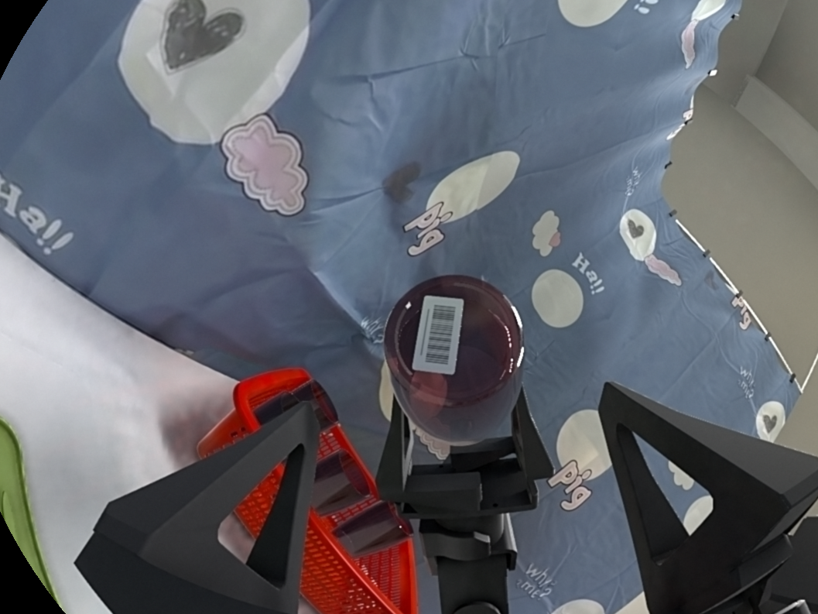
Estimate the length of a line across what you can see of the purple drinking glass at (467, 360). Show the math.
True size ~ 5.1 cm
Opposite edges: (385, 360), (524, 360)
Size in the image = 524 - 385 = 139 px
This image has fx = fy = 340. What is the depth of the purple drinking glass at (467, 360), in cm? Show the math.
Distance = focal length * true size / size in the image = 340 * 5.1 / 139 = 12.5 cm
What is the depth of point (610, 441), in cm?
9.9
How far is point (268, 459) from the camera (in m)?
0.07
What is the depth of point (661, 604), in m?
0.06
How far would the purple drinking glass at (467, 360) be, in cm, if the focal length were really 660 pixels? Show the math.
Distance = focal length * true size / size in the image = 660 * 5.1 / 139 = 24.2 cm
